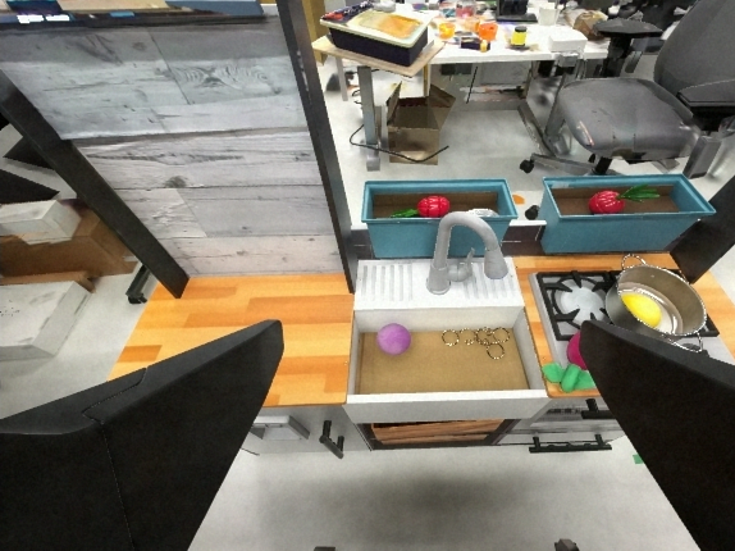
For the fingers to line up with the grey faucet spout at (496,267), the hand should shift 125 mm right.
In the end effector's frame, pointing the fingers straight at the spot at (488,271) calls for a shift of 116 mm right and 113 mm down.
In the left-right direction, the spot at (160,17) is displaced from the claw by 253 mm left.
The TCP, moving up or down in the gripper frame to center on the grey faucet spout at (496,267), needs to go 104 mm down.
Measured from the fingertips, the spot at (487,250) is 414 mm away.
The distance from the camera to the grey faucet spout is 506 mm.
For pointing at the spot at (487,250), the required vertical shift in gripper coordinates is down.
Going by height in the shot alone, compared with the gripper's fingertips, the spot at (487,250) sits higher.
